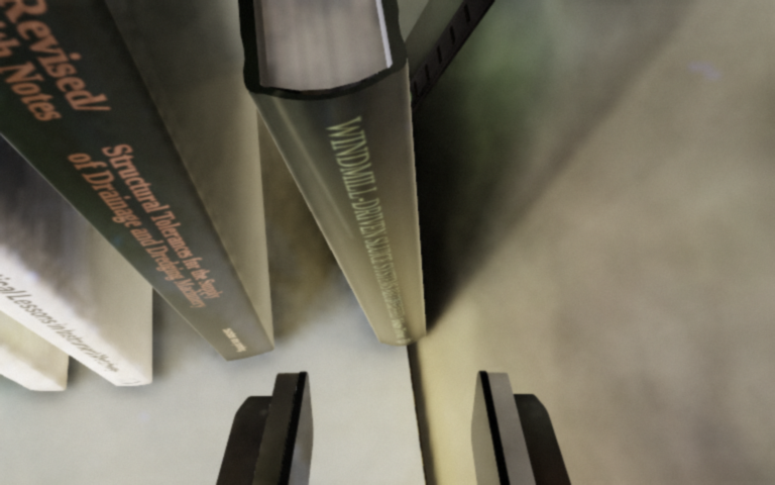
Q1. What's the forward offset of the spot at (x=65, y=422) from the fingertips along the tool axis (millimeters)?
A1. 68 millimeters

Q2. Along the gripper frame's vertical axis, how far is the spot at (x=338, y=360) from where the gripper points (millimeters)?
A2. down by 89 millimeters

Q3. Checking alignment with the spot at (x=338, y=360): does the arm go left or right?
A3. left

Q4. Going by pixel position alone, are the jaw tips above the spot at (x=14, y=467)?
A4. yes

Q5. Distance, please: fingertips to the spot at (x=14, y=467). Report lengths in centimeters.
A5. 17.5 centimeters

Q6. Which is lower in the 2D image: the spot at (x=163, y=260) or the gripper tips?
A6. the gripper tips

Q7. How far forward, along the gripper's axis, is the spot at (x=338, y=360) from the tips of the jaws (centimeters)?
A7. 11.7 centimeters

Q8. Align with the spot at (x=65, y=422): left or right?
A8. left

